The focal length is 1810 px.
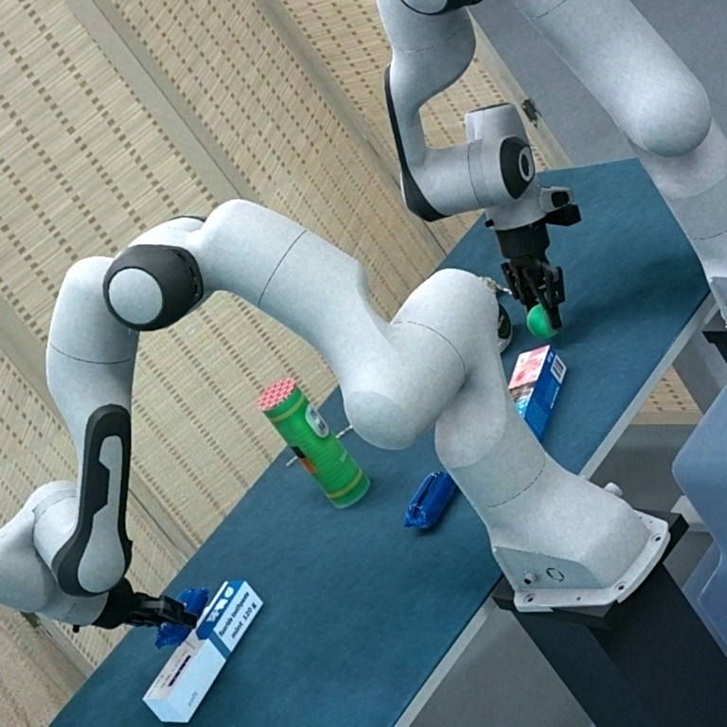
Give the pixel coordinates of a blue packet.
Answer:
(168, 633)

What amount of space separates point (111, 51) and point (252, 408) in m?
0.686

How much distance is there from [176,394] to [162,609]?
2.701 ft

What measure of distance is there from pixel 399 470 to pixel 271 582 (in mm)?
253

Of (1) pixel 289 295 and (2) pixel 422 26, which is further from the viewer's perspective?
(2) pixel 422 26

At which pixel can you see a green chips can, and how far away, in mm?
[315,440], 2649 mm

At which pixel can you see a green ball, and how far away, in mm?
(534, 323), 2692 mm

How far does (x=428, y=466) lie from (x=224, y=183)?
749 mm

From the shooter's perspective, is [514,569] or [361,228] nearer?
[514,569]

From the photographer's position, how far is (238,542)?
9.228 ft

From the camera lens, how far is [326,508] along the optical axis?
2.735 m

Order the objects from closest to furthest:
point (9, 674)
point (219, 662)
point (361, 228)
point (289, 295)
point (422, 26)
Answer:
point (289, 295)
point (422, 26)
point (219, 662)
point (9, 674)
point (361, 228)

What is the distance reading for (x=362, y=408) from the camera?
203.1 centimetres

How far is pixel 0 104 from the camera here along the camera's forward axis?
298.1 centimetres

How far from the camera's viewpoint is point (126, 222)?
3.099 m

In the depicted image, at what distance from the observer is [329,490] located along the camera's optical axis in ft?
8.829

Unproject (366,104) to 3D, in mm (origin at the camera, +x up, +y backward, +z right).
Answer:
(503, -3509, 6)

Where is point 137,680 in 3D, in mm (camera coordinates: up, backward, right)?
(-465, -2653, -331)

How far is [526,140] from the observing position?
2.613 meters

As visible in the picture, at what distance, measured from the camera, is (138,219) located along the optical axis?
3.105 m
